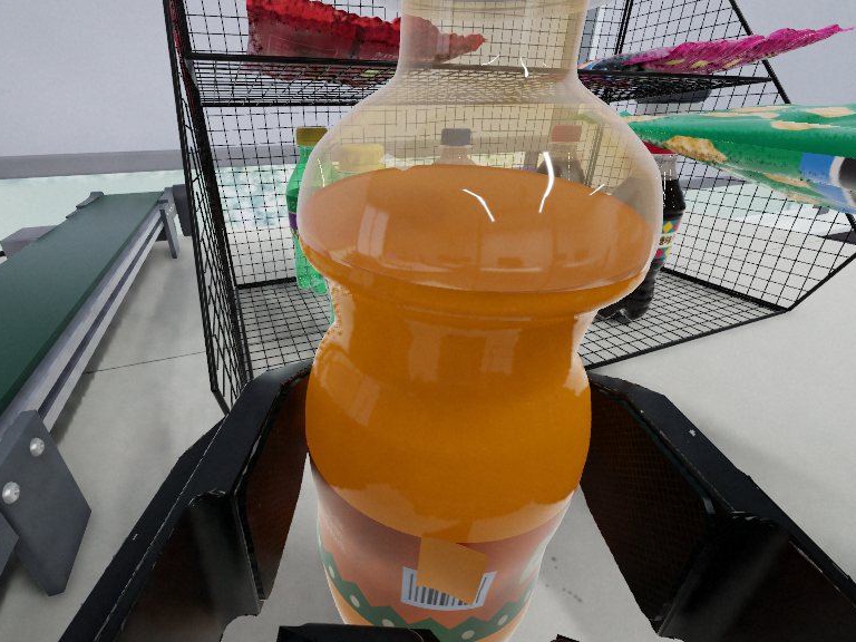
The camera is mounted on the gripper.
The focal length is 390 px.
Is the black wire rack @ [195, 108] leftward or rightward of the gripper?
left

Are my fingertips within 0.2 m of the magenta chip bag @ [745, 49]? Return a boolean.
false

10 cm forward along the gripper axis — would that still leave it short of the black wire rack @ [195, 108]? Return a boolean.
true

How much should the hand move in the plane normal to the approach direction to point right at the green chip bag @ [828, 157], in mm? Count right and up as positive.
(113, 50)

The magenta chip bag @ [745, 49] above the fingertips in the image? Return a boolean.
true

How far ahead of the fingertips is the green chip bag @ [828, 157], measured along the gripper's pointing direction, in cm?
3.9

